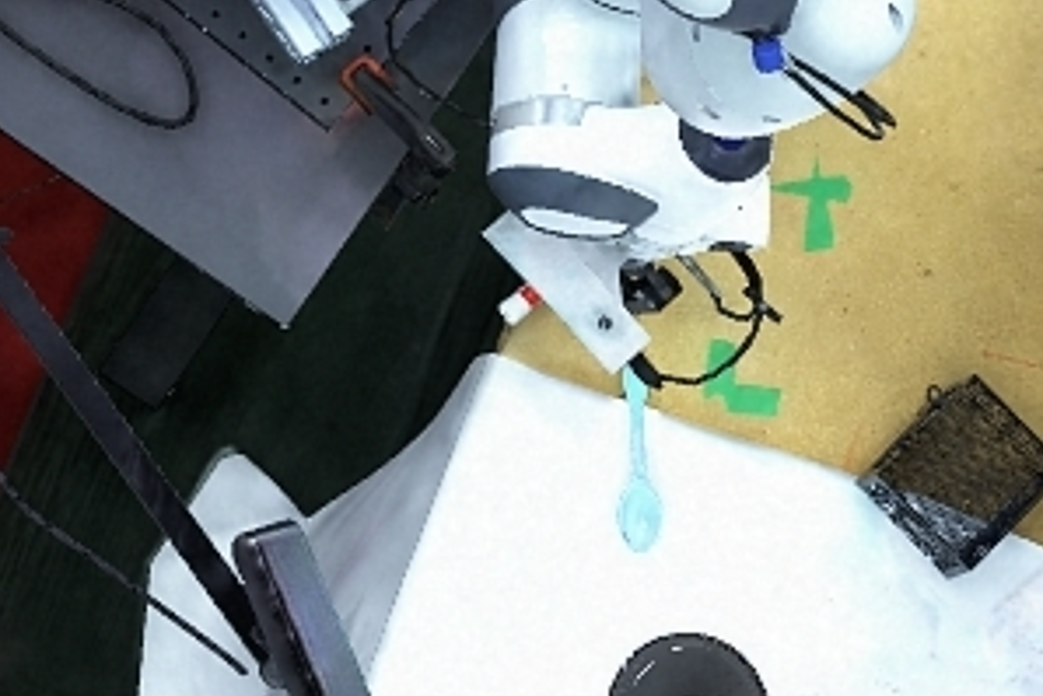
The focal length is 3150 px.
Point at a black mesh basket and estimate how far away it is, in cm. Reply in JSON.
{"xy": [971, 554], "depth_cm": 236.9}
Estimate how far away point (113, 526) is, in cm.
307.1
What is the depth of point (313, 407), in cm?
310.3
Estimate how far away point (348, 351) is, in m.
3.116
